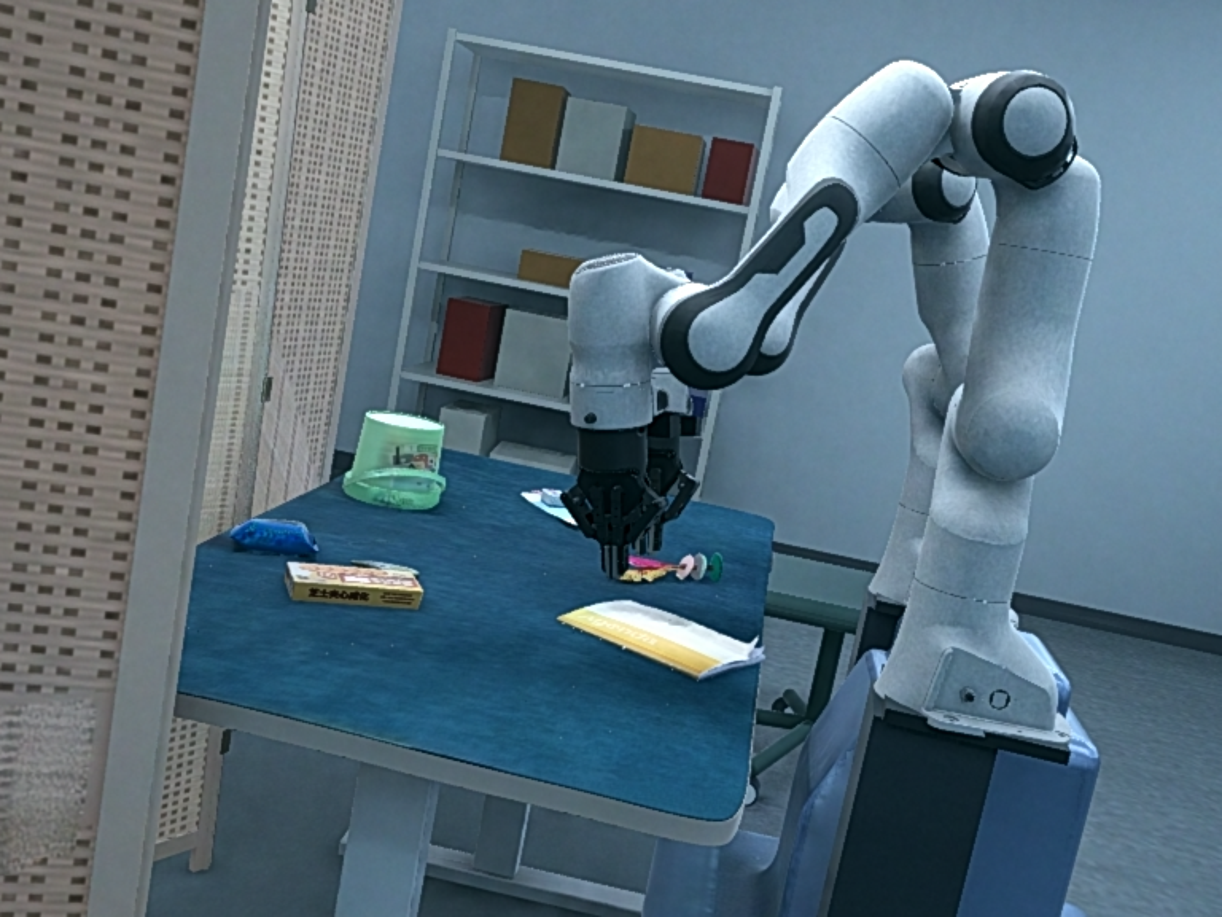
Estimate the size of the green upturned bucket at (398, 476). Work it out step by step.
True span ≈ 12.6 cm
Edges: (356, 453), (438, 467)
Apparent span = √((438 - 356)² + (467 - 453)²) = 83 px
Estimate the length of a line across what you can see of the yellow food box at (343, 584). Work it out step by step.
True span ≈ 15.9 cm
Edges: (285, 580), (423, 591)
Apparent span = √((423 - 285)² + (591 - 580)²) = 138 px
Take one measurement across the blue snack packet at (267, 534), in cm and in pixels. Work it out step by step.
True span ≈ 11.0 cm
Edges: (232, 531), (314, 540)
Apparent span = √((314 - 232)² + (540 - 531)²) = 82 px
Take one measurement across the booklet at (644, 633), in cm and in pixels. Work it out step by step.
True span ≈ 22.5 cm
Edges: (571, 611), (747, 665)
Apparent span = √((747 - 571)² + (665 - 611)²) = 184 px
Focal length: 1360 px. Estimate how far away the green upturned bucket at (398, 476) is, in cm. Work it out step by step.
Depth = focal length × true span / apparent span = 1360 × 12.6 / 83 = 206.5 cm
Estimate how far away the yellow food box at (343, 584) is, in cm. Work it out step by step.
Depth = focal length × true span / apparent span = 1360 × 15.9 / 138 = 156.7 cm
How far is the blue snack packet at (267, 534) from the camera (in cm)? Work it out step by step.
Depth = focal length × true span / apparent span = 1360 × 11.0 / 82 = 182.4 cm
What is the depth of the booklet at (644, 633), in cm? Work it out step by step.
Depth = focal length × true span / apparent span = 1360 × 22.5 / 184 = 166.3 cm
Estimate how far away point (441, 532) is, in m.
1.964
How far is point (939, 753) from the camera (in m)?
1.521
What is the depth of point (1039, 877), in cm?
172.8
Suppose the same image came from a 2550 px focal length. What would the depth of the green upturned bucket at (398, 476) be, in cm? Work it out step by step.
Depth = focal length × true span / apparent span = 2550 × 12.6 / 83 = 387.1 cm
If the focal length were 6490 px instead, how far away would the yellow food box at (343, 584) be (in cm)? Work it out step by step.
Depth = focal length × true span / apparent span = 6490 × 15.9 / 138 = 747.8 cm
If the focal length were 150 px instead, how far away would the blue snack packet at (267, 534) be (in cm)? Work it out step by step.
Depth = focal length × true span / apparent span = 150 × 11.0 / 82 = 20.1 cm
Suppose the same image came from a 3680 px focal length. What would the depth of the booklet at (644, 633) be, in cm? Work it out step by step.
Depth = focal length × true span / apparent span = 3680 × 22.5 / 184 = 450.0 cm
